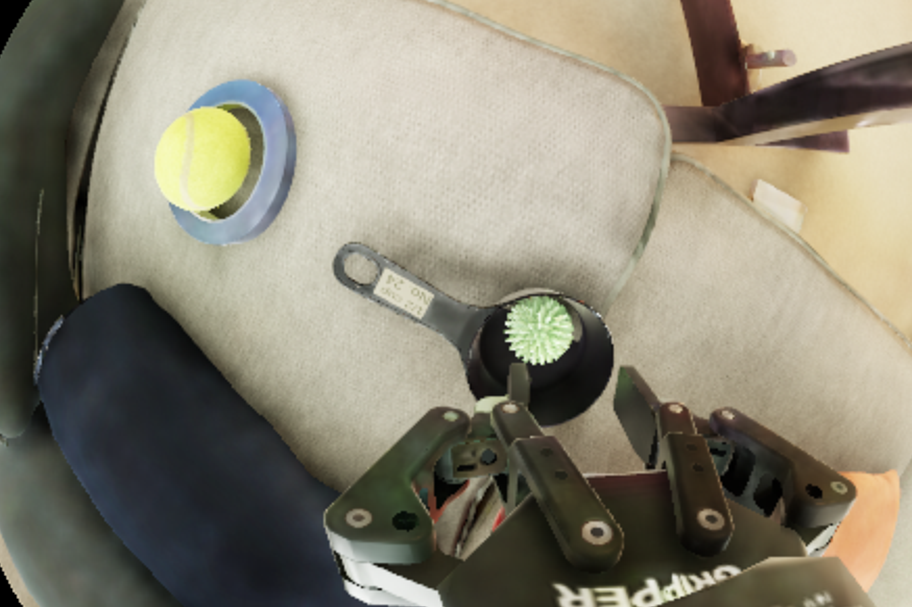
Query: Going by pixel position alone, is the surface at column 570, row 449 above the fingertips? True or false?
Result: False.
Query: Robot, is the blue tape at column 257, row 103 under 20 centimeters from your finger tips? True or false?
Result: False.
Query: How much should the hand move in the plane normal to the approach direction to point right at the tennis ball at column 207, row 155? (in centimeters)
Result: Aligning the claw with the tennis ball at column 207, row 155 in the gripper's frame takes 18.9 centimeters to the left and 11.4 centimeters up.
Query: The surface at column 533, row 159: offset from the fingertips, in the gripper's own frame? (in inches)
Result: The fingertips will meet the surface at column 533, row 159 after a gripper-frame move of 0.5 inches to the left, 3.9 inches up and 2.2 inches forward.
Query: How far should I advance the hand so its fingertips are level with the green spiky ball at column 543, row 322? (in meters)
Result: About 0.058 meters along the axis.
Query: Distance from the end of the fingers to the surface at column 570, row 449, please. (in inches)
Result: Estimated at 6.4 inches.
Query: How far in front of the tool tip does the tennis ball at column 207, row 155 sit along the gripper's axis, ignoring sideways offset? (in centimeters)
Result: 2.5 centimeters ahead.
